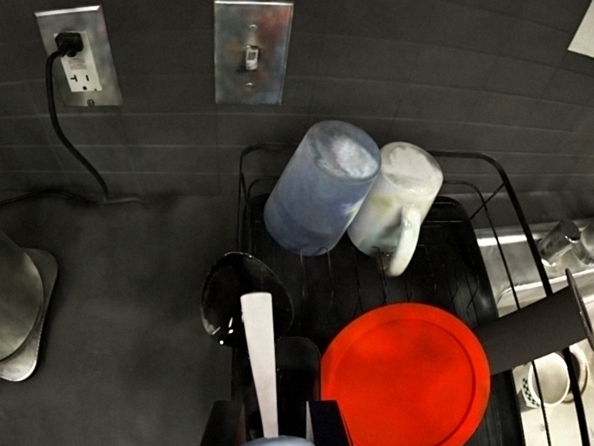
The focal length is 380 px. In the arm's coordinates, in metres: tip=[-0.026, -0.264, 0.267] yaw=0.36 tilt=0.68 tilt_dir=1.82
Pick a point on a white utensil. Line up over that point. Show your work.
White utensil: pixel (262, 368)
Going straight down, the gripper lands at: (254, 437)
Offset right in the image ≈ 0.004 m
Offset up in the image ≈ 0.044 m
Image right, in the arm's axes = (cos(yaw), sin(yaw)) = (cos(0.36), sin(0.36)) = (0.936, 0.352)
Image up, in the arm's axes = (-sin(yaw), cos(yaw)) = (-0.352, 0.936)
Move = offset right × image right + offset up × image up = 0.004 × (0.936, 0.352) + 0.044 × (-0.352, 0.936) = (-0.012, 0.043) m
Target = tip + move = (-0.026, -0.264) + (-0.012, 0.043) = (-0.038, -0.221) m
Length of the move = √((-0.012)² + 0.043²) = 0.045 m
Lined up before moving (within 0.02 m)? 0.045 ≥ 0.02, so no
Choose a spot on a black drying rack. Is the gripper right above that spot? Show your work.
Black drying rack: pixel (505, 178)
Going straight down, the gripper lands at: (254, 437)
Offset right in the image ≈ 0.281 m
Offset up in the image ≈ 0.241 m
Image right, in the arm's axes = (cos(yaw), sin(yaw)) = (cos(0.36), sin(0.36)) = (0.936, 0.352)
Image up, in the arm's axes = (-sin(yaw), cos(yaw)) = (-0.352, 0.936)
Move = offset right × image right + offset up × image up = 0.281 × (0.936, 0.352) + 0.241 × (-0.352, 0.936) = (0.178, 0.324) m
Target = tip + move = (-0.026, -0.264) + (0.178, 0.324) = (0.152, 0.060) m
Length of the move = √(0.178² + 0.324²) = 0.370 m
Lined up (within 0.02 m)? 0.370 ≥ 0.02, so no
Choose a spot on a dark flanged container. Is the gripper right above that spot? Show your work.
Dark flanged container: pixel (504, 348)
Going straight down, the gripper lands at: (254, 437)
Offset right in the image ≈ 0.215 m
Offset up in the image ≈ 0.053 m
Image right, in the arm's axes = (cos(yaw), sin(yaw)) = (cos(0.36), sin(0.36)) = (0.936, 0.352)
Image up, in the arm's axes = (-sin(yaw), cos(yaw)) = (-0.352, 0.936)
Move = offset right × image right + offset up × image up = 0.215 × (0.936, 0.352) + 0.053 × (-0.352, 0.936) = (0.183, 0.125) m
Target = tip + move = (-0.026, -0.264) + (0.183, 0.125) = (0.157, -0.139) m
Length of the move = √(0.183² + 0.125²) = 0.222 m
Lined up (within 0.02 m)? 0.222 ≥ 0.02, so no
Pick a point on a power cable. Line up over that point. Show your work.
Power cable: pixel (51, 57)
Going straight down, the gripper lands at: (254, 437)
Offset right in the image ≈ -0.177 m
Offset up in the image ≈ 0.237 m
Image right, in the arm's axes = (cos(yaw), sin(yaw)) = (cos(0.36), sin(0.36)) = (0.936, 0.352)
Image up, in the arm's axes = (-sin(yaw), cos(yaw)) = (-0.352, 0.936)
Move = offset right × image right + offset up × image up = -0.177 × (0.936, 0.352) + 0.237 × (-0.352, 0.936) = (-0.249, 0.160) m
Target = tip + move = (-0.026, -0.264) + (-0.249, 0.160) = (-0.275, -0.104) m
Length of the move = √((-0.249)² + 0.160²) = 0.296 m
Lined up before moving (within 0.02 m)? 0.296 ≥ 0.02, so no
